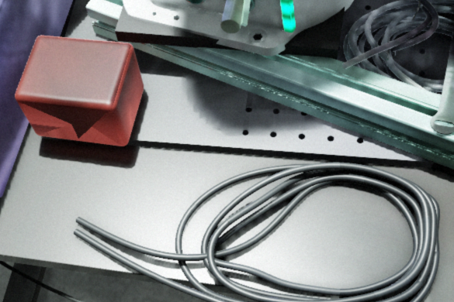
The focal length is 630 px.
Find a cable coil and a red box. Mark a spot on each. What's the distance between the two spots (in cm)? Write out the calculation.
Cable coil: at (427, 231), depth ~ 50.9 cm
Red box: at (64, 78), depth ~ 55.5 cm
Gap across the image ~ 32.7 cm
Depth gap = 55.5 - 50.9 = 4.6 cm
Distance = sqrt(gap across the image**2 + depth gap**2) = sqrt(32.7**2 + 4.6**2) = 33.0 cm
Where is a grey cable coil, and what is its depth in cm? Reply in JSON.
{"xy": [410, 18], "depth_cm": 59.7}
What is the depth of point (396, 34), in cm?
59.1
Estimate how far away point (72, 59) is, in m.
0.563
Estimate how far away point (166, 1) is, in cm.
58.6
